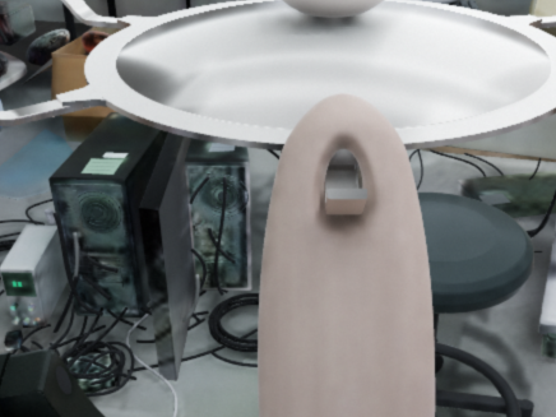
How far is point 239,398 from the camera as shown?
1.58 metres

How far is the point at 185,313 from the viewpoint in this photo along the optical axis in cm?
175.1

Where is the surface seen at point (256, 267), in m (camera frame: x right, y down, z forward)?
(-0.053, 0.149, 2.014)

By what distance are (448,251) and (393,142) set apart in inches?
44.62

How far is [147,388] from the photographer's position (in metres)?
1.62

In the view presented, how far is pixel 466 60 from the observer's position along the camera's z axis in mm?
131

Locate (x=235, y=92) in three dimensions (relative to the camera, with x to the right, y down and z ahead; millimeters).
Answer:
(-6, -18, 123)

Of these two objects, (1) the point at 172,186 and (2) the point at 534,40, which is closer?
(2) the point at 534,40

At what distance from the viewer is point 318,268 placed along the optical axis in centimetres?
9.7

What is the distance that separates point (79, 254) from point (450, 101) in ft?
5.58

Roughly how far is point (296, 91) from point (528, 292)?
187.8cm

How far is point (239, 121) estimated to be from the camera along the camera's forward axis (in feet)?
0.38

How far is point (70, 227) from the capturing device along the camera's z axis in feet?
5.64

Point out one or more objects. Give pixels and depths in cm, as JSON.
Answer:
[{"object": "black stool", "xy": [471, 240], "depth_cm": 123.0}, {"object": "steel utensil stand", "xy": [182, 58], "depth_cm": 13.6}, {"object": "beige ladle", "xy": [346, 360], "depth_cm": 9.8}]

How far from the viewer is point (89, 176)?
65.94 inches

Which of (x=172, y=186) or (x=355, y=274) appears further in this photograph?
(x=172, y=186)

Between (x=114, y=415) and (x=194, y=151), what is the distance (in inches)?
23.78

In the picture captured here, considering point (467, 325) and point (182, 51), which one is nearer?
point (182, 51)
